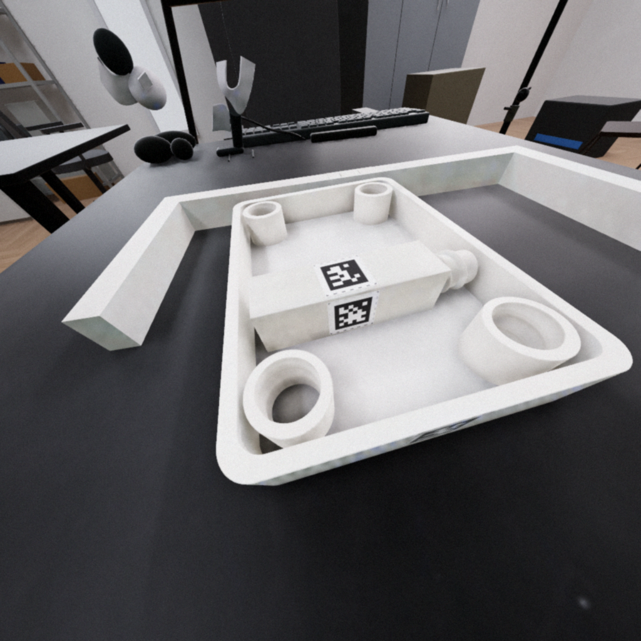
<question>What's the camera's distance to point x=274, y=176 in cm?</question>
<answer>about 32.4 centimeters</answer>
<question>Report the depth value at the keyboard at x=284, y=129. (Unit: cm)</question>
<answer>about 46.9 centimeters</answer>
<question>How far off is point x=280, y=420 from point x=586, y=426 in cm?</question>
<answer>about 13.0 centimeters</answer>
